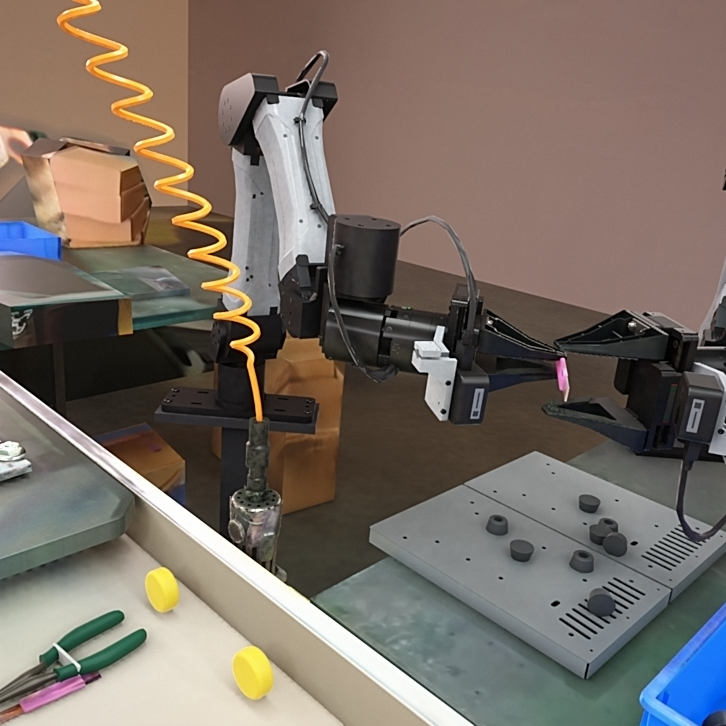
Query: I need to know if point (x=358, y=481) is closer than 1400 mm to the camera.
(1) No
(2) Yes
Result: 1
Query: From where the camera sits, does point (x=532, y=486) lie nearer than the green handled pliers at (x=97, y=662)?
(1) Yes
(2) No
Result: 2
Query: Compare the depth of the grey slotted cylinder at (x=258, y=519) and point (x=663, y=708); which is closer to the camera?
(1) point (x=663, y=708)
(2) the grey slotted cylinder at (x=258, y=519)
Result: 1
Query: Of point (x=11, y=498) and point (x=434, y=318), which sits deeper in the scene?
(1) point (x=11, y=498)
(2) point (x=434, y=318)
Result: 1
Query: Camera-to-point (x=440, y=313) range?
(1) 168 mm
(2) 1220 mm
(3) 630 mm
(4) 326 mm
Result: 3
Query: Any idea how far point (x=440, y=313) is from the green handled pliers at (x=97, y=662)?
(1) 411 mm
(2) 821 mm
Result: 1
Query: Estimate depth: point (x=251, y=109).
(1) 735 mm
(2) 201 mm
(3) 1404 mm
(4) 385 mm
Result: 1
